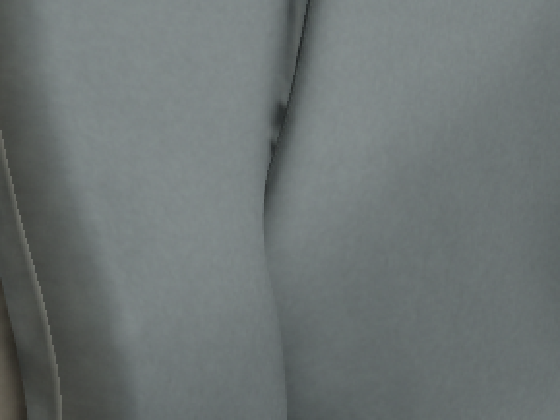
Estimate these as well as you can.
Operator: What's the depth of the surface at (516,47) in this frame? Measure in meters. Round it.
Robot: Somewhere near 0.23 m.
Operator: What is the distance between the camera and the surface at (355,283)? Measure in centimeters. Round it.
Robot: Close to 20 cm.
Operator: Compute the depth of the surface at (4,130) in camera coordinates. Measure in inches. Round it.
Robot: 6 in, roughly.
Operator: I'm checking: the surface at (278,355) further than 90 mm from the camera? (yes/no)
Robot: Yes
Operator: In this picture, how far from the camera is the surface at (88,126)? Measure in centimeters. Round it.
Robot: About 15 cm from the camera.
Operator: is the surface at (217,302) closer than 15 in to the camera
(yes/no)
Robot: Yes
